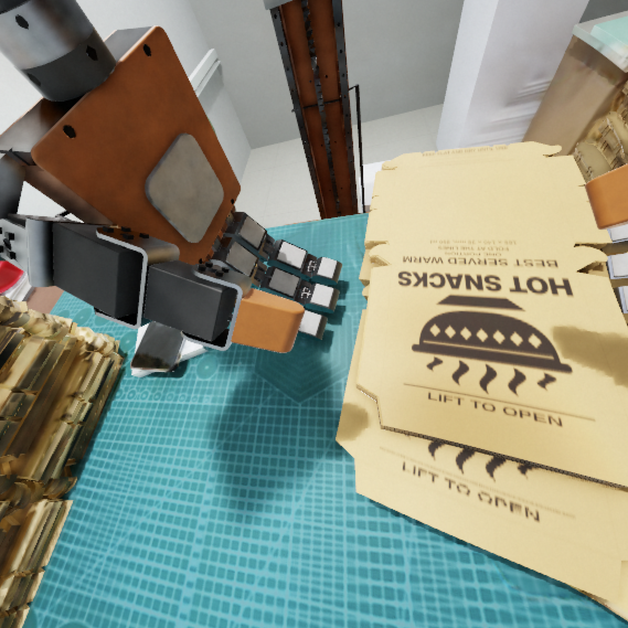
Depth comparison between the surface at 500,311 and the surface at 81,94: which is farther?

The surface at 500,311

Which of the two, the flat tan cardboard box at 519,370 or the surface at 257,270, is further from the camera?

The surface at 257,270

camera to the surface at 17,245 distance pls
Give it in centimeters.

10.8 cm

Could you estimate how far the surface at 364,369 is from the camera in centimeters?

23.6 cm

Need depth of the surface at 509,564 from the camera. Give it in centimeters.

20.6 cm

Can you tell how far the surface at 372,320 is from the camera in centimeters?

25.6 cm

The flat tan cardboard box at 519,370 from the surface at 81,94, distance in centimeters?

34.0 cm

